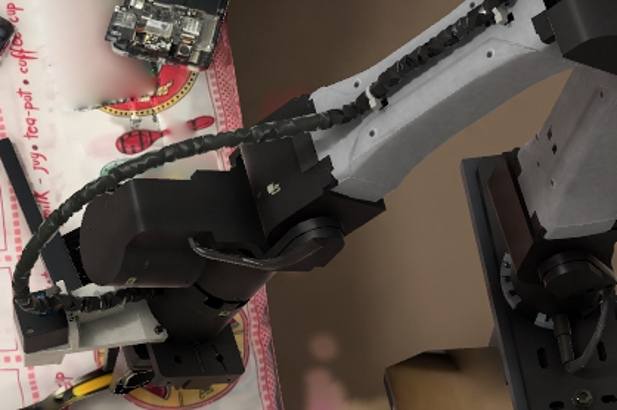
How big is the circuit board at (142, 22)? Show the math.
Real size ~ 6.4 cm
Edges: (112, 15), (198, 36)
Apparent size = sqrt((198 - 112)**2 + (36 - 15)**2) = 89 px
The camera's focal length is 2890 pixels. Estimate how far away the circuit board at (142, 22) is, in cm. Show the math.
Depth = focal length * real size / apparent size = 2890 * 6.4 / 89 = 207.8 cm
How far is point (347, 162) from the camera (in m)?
1.668
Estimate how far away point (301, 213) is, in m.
1.690
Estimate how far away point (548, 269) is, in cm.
182.9
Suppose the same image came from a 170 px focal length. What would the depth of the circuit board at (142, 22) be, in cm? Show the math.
Depth = focal length * real size / apparent size = 170 * 6.4 / 89 = 12.2 cm
